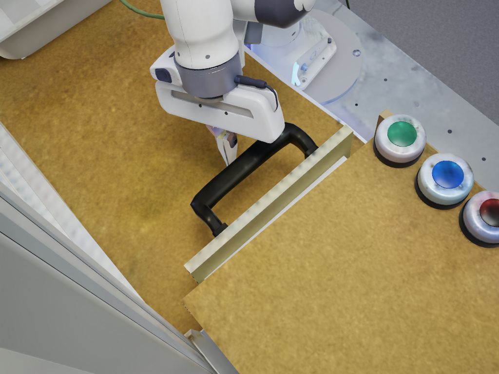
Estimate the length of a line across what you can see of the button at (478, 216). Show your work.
Real size ≈ 7.0 cm
Edges: (478, 192), (478, 245)
Size in the image = 245 − 192 = 53 px
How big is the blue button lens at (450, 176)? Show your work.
Real size ≈ 3.9 cm
Edges: (435, 166), (460, 183)
Size in the image = √((460 − 435)² + (183 − 166)²) = 30 px
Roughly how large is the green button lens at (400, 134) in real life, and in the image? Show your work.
Real size ≈ 3.9 cm
Edges: (387, 134), (416, 134)
Size in the image = 416 − 387 = 29 px
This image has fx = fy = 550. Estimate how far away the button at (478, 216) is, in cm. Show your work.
Depth = focal length × real size / size in the image = 550 × 7.0 / 53 = 72.6 cm
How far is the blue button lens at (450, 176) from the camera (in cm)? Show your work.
Depth = focal length × real size / size in the image = 550 × 3.9 / 30 = 71.5 cm
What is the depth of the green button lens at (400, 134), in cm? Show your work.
Depth = focal length × real size / size in the image = 550 × 3.9 / 29 = 74.0 cm
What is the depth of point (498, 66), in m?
2.251
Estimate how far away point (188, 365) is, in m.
0.518
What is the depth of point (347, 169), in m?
0.781
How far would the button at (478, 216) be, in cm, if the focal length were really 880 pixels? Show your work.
Depth = focal length × real size / size in the image = 880 × 7.0 / 53 = 116.2 cm
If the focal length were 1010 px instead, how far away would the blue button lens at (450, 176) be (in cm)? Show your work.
Depth = focal length × real size / size in the image = 1010 × 3.9 / 30 = 131.3 cm
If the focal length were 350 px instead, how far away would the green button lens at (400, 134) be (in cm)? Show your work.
Depth = focal length × real size / size in the image = 350 × 3.9 / 29 = 47.1 cm
